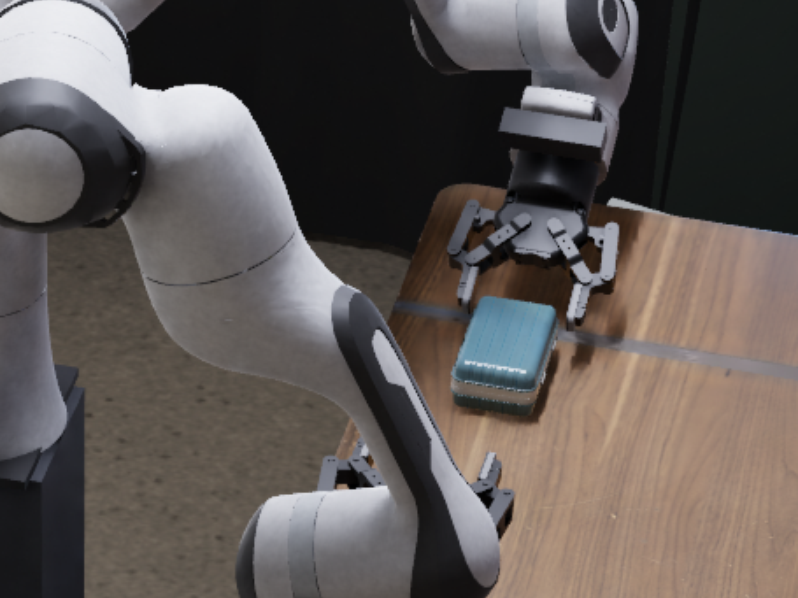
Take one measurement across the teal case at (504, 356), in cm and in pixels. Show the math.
Actual size ≈ 7.8 cm
Opposite edges: (461, 342), (547, 370)
Size in pixels = √((547 − 461)² + (370 − 342)²) = 90 px
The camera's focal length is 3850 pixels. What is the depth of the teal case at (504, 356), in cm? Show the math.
Depth = focal length × actual size ÷ size in pixels = 3850 × 7.8 ÷ 90 = 333.7 cm
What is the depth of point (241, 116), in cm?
252.6
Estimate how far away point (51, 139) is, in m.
2.442
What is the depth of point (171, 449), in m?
4.705
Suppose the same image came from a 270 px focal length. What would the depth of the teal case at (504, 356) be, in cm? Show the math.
Depth = focal length × actual size ÷ size in pixels = 270 × 7.8 ÷ 90 = 23.4 cm
